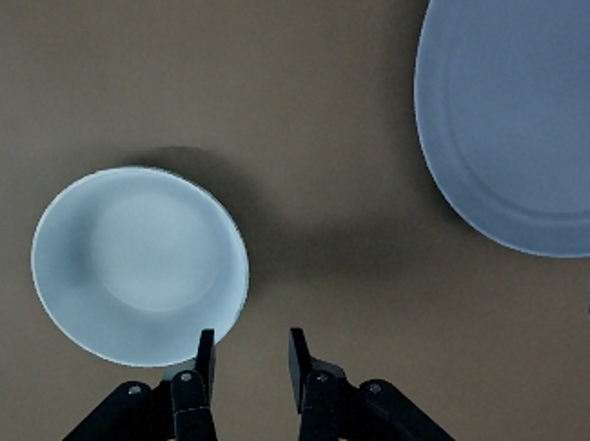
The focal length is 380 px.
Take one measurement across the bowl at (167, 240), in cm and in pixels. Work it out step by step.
True span ~ 12.1 cm
Opposite edges: (31, 265), (248, 265)
Span in pixels = 248 - 31 = 217 px
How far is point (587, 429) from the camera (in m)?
0.311
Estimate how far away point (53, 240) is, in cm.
22.0
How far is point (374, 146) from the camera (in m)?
0.234
